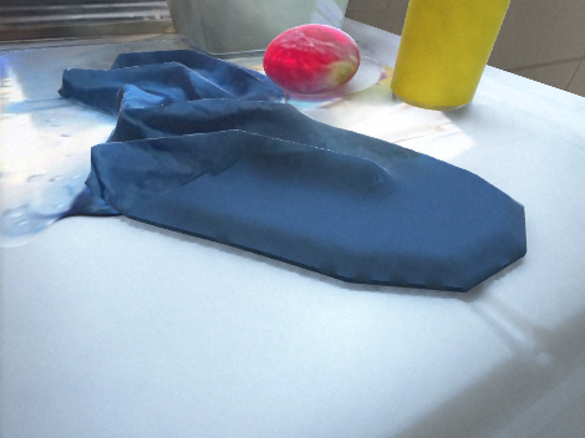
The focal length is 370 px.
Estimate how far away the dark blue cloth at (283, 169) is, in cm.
15.1
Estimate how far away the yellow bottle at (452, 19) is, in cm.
20.7
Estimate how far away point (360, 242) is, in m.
0.119
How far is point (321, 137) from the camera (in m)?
0.177
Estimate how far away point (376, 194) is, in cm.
13.8
